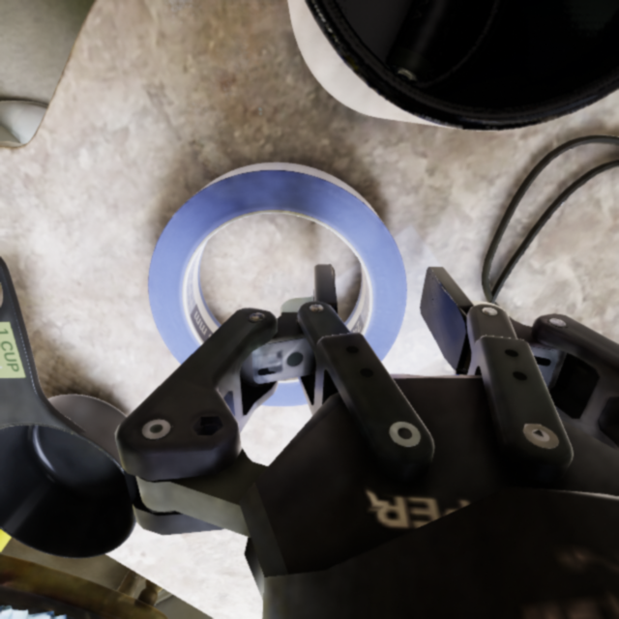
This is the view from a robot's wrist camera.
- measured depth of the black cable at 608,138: 6.3 inches.
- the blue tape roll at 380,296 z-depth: 6.6 inches.
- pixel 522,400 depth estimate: 3.3 inches.
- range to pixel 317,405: 4.4 inches.
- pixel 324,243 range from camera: 7.2 inches.
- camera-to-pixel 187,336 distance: 6.8 inches.
